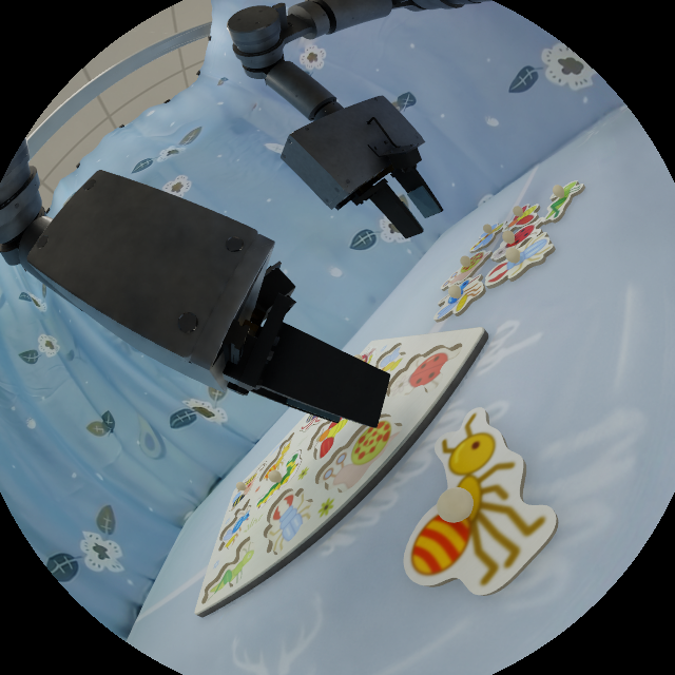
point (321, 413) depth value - 16.2 cm
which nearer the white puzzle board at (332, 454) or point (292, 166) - the white puzzle board at (332, 454)
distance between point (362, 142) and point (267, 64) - 15.5 cm
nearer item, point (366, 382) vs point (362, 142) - point (366, 382)
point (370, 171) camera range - 21.2 cm
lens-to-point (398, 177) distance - 26.1 cm
